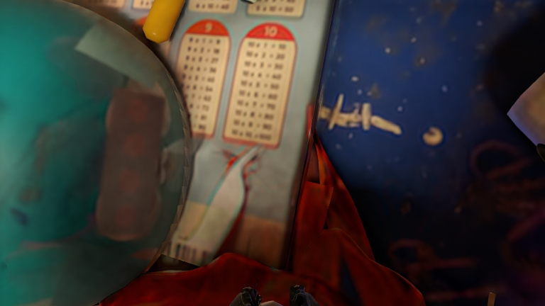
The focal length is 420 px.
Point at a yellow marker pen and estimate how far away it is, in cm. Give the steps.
Position in the image: (164, 13)
Edges: (149, 12), (175, 23)
Size in the image = sqrt((175 - 149)^2 + (23 - 12)^2) = 28 px
Real size ≈ 1.3 cm
Distance from the camera = focal length * real size / size in the image = 420 * 1.3 / 28 = 19.5 cm
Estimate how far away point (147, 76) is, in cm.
17.9
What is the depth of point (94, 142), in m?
0.147
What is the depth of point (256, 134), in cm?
19.1
